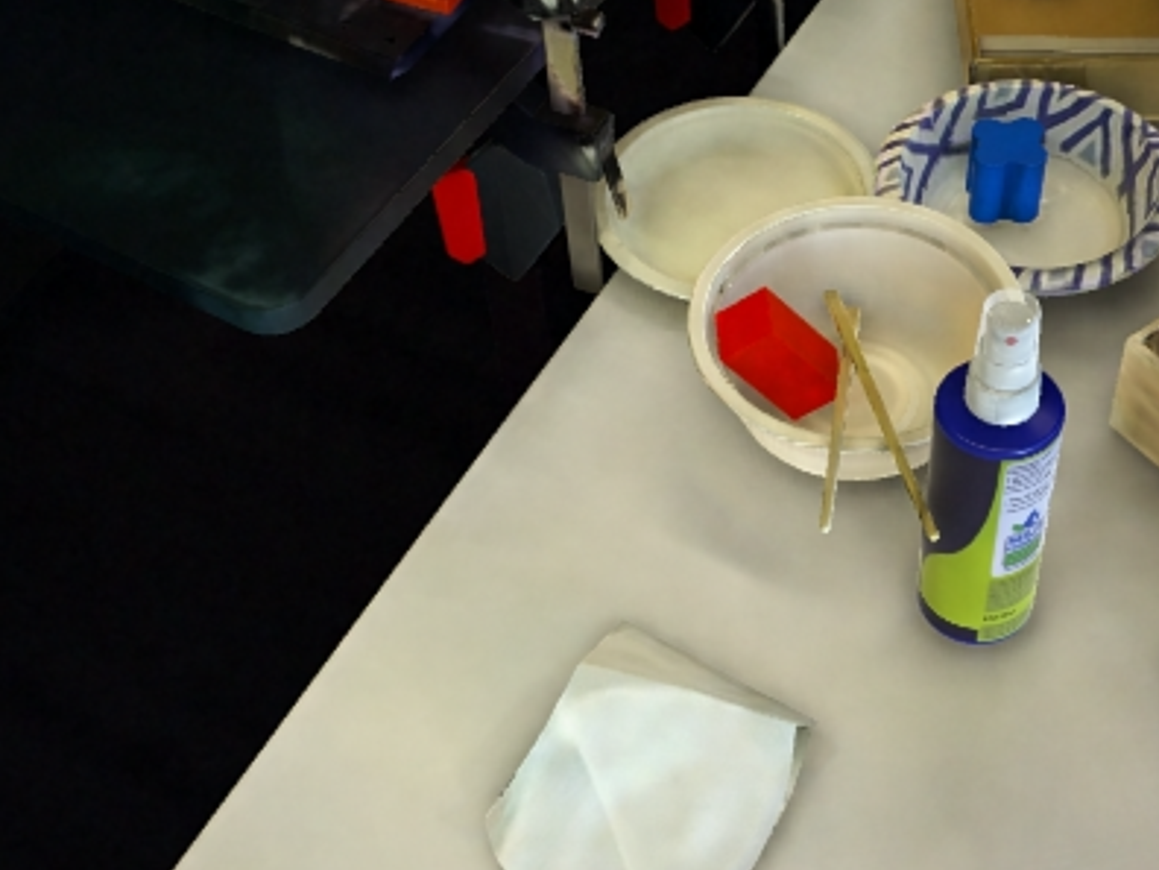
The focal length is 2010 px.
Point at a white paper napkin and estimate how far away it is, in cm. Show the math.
Position in the image: (651, 760)
Edge pixels: (539, 735), (760, 851)
Size in the image = √((760 - 539)² + (851 - 735)²) = 250 px
True size ≈ 10.3 cm
Distance from the camera = focal length · true size / size in the image = 2010 · 10.3 / 250 = 82.8 cm
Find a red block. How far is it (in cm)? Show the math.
Position in the image: (803, 358)
Edge pixels: (749, 386), (804, 322)
Size in the image = √((804 - 749)² + (386 - 322)²) = 84 px
True size ≈ 4.0 cm
Distance from the camera = focal length · true size / size in the image = 2010 · 4.0 / 84 = 95.7 cm
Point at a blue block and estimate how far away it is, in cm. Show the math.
Position in the image: (996, 174)
Edge pixels: (1006, 123), (1006, 218)
Size in the image = 218 - 123 = 95 px
True size ≈ 4.8 cm
Distance from the camera = focal length · true size / size in the image = 2010 · 4.8 / 95 = 101.6 cm
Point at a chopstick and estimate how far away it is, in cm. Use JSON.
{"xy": [864, 373], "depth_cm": 91.4}
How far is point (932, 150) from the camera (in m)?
1.039
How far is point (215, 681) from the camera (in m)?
1.788
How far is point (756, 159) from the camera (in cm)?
107.5
